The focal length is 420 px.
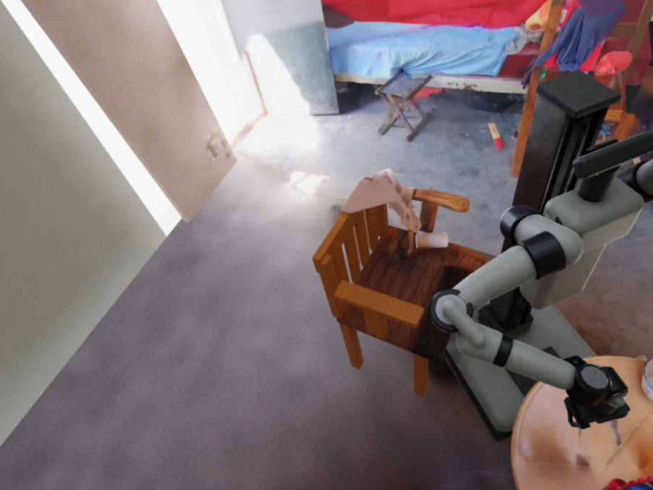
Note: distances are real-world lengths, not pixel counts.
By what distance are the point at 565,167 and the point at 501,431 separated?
38.31 inches

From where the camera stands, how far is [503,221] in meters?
1.009

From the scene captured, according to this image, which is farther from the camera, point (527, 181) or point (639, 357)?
point (639, 357)

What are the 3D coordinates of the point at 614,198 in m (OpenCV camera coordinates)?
(0.652, -0.105, 0.925)

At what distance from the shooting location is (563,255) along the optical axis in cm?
82.5

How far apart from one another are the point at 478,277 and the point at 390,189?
0.649 metres

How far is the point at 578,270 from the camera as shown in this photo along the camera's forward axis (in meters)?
1.110

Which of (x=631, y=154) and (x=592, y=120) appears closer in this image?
(x=631, y=154)

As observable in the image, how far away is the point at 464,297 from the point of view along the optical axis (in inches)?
33.82

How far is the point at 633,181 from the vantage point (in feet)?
3.128

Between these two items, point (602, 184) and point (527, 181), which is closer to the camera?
point (602, 184)

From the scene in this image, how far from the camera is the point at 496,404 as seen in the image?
1.475m

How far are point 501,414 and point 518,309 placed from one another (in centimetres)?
37.0

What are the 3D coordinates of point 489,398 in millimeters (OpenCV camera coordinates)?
(596, 550, 1493)

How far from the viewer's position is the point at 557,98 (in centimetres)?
87.0

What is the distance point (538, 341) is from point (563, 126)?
3.238ft

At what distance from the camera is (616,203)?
0.916 metres
